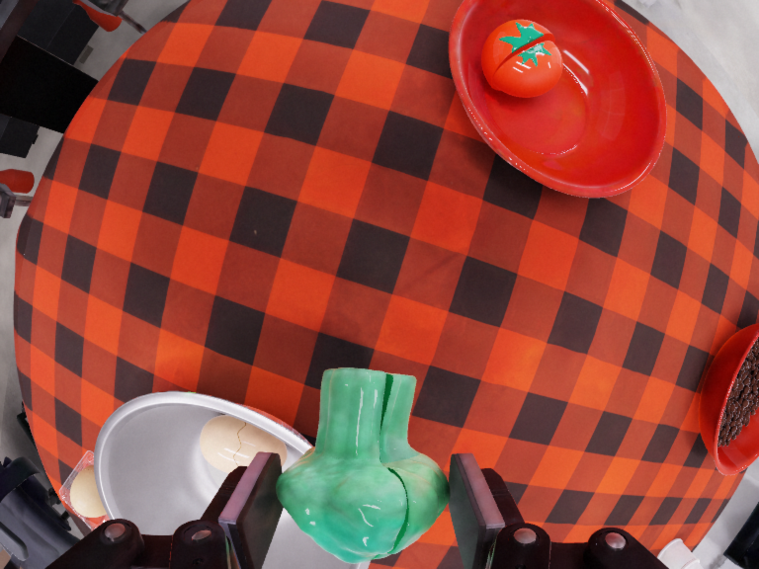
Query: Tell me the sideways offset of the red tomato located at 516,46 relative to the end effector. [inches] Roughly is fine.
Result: Right: 4 inches
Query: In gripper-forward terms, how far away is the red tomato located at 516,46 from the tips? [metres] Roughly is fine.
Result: 0.10 metres
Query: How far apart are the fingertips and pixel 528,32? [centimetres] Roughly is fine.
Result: 25 centimetres
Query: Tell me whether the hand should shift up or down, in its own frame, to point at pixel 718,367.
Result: Down
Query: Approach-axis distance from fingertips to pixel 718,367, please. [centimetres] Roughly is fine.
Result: 12 centimetres
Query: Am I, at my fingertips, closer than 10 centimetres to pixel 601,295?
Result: No
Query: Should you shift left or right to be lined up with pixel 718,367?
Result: Right
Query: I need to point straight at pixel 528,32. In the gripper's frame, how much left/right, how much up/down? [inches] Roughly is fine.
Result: Right: 4 inches / up: 8 inches
